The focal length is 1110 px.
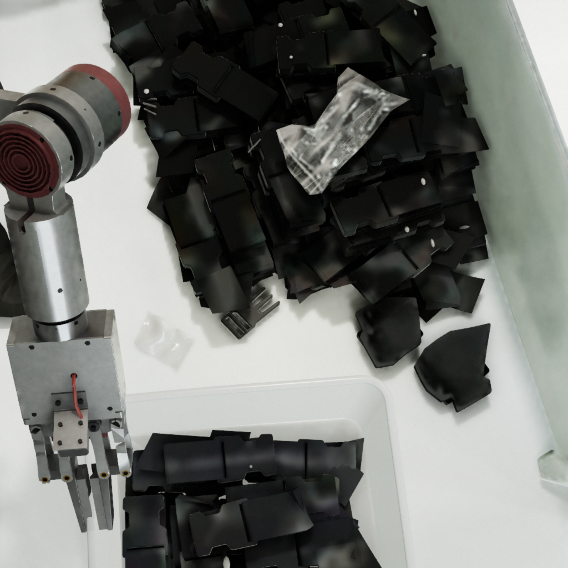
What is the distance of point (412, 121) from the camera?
45.36 inches

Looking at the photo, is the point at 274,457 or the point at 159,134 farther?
the point at 159,134

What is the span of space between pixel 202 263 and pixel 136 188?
0.447 feet

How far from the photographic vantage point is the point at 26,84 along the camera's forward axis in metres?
1.281

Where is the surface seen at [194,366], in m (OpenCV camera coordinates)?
(-0.096, 0.089, 1.195)

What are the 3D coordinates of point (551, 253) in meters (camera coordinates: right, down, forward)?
(0.251, -0.028, 1.043)

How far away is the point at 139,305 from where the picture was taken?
121.2cm

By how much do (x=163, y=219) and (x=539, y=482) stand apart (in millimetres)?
495

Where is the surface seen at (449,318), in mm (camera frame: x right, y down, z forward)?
(181, 38, 1217)

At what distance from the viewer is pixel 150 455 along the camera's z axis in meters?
1.129

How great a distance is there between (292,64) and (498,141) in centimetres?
23.1

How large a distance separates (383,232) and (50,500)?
444 millimetres

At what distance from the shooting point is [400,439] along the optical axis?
1179 mm

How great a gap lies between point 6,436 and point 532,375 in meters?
0.565

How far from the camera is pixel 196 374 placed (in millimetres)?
1192

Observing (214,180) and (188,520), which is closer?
(188,520)

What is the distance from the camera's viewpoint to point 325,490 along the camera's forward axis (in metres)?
1.114

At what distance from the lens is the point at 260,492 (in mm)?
1111

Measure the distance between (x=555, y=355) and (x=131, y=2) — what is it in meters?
0.608

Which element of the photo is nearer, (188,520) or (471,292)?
(188,520)

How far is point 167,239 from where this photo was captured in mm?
1234
